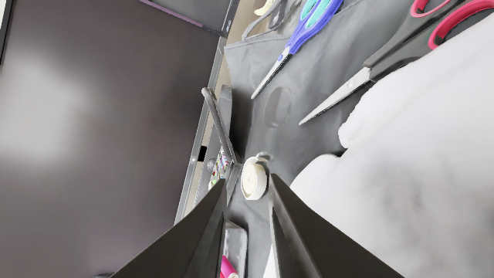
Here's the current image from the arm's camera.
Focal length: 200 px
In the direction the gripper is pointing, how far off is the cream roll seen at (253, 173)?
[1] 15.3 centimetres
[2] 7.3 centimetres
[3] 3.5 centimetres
[1] 15.3 centimetres
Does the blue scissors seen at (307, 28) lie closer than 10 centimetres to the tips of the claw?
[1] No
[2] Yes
[1] No
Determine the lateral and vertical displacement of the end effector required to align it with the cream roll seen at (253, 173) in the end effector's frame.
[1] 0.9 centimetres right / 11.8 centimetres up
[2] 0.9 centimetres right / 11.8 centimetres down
[2] 0.9 centimetres right / 11.8 centimetres down
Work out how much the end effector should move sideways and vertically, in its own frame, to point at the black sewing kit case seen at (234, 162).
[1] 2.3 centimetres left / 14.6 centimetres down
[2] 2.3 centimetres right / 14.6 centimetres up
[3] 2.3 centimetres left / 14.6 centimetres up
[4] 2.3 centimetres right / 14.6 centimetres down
[1] 2.3 centimetres left / 14.6 centimetres down
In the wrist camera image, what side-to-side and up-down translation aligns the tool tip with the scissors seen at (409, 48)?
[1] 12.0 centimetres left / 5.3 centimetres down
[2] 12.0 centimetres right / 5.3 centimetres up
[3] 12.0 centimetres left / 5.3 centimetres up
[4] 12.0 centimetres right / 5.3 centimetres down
[2] 12.0 centimetres right / 5.3 centimetres up
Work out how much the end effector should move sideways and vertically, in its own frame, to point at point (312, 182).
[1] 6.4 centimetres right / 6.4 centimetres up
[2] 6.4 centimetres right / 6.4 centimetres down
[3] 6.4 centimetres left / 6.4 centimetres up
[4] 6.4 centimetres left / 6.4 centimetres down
[2] 6.4 centimetres right / 6.4 centimetres down
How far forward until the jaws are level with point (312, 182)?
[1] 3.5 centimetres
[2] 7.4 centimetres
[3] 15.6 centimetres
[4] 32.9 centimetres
[2] 7.4 centimetres
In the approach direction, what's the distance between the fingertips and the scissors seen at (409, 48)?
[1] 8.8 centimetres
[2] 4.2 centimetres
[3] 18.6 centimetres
[1] 8.8 centimetres
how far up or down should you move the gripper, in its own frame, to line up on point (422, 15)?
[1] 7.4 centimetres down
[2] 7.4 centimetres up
[2] 7.4 centimetres up
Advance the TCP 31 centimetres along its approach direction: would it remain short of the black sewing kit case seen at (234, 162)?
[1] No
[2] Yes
[1] No
